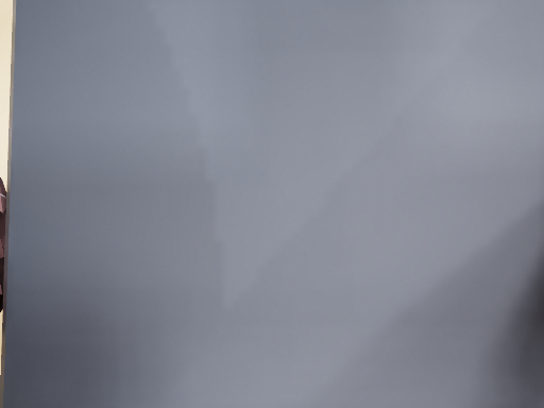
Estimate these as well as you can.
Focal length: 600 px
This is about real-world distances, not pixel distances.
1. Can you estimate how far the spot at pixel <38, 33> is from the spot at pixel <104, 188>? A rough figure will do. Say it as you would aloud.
One inch
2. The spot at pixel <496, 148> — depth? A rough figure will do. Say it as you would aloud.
Four inches
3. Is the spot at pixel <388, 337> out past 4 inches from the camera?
Nope
